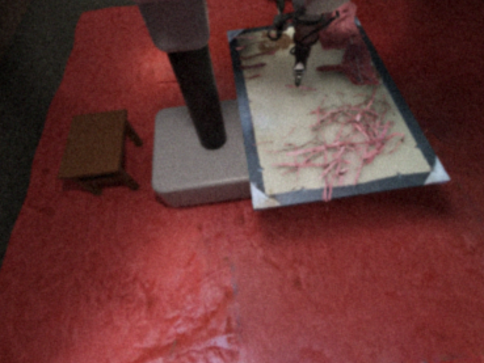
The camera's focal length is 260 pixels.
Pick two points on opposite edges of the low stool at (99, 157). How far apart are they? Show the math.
Real size ≈ 43.5 cm
Opposite edges: (96, 195), (104, 111)
Size in the image = √((104 - 96)² + (195 - 111)²) = 84 px
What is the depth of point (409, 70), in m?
1.75
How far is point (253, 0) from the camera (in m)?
2.23
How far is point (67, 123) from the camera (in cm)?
161.9
